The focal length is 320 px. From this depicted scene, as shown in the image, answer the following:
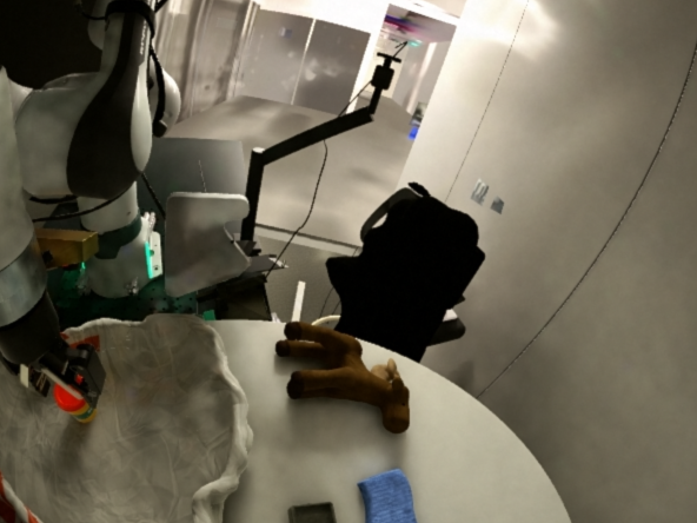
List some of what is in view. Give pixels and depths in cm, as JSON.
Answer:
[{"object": "brown plush toy", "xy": [338, 384], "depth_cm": 40.4}]

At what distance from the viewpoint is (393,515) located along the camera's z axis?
11.56 inches

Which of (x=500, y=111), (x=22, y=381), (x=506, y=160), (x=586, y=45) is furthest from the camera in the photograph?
(x=500, y=111)

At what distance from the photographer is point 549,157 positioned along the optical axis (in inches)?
34.89

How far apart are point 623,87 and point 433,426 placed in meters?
0.990

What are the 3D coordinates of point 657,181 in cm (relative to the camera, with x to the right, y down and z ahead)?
(71.9, -18.9, 47.3)

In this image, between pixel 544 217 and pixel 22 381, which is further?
pixel 544 217

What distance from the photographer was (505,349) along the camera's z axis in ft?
3.091

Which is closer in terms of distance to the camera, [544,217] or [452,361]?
[544,217]

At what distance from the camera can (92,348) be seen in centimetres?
22.8

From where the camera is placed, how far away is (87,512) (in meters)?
0.188

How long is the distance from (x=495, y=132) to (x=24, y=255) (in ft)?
5.033

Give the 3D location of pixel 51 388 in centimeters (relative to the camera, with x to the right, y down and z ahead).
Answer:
(-41.3, 17.3, 27.7)

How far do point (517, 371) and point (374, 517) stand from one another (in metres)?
0.757

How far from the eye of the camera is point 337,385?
40.4 centimetres

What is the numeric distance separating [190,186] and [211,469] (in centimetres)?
82.8

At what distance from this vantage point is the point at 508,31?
116.9cm

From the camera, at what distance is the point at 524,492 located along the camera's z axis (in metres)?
0.354
